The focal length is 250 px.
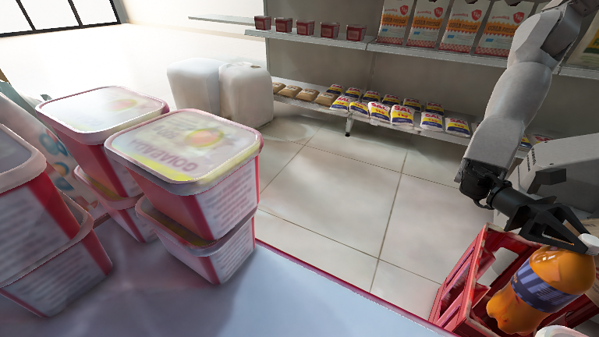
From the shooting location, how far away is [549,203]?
1.627ft

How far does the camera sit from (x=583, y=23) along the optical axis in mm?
1208

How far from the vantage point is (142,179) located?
202 mm

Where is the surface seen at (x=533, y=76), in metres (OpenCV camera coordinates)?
(0.552, -0.216, 0.577)

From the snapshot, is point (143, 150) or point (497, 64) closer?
point (143, 150)

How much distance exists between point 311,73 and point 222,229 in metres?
1.984

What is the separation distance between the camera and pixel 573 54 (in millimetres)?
1129

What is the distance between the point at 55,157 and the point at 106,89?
10.9 centimetres

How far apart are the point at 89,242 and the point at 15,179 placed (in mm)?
103

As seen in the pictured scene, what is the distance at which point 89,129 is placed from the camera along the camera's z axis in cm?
21.3

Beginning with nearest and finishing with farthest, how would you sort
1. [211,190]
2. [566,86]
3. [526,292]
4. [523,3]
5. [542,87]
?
[211,190]
[526,292]
[542,87]
[523,3]
[566,86]

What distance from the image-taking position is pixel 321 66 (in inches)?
76.33

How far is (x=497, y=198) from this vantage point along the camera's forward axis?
20.86 inches

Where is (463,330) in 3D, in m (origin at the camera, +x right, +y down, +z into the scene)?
(0.317, 0.313, 0.474)

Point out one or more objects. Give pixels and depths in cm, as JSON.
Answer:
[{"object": "tall tub", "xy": [193, 185], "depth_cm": 16.0}, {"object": "orange drink bottle", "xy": [540, 278], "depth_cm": 46.1}]

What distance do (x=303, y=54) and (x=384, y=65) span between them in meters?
0.639

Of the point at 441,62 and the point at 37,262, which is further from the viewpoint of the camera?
the point at 441,62

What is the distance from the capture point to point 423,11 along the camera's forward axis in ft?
4.282
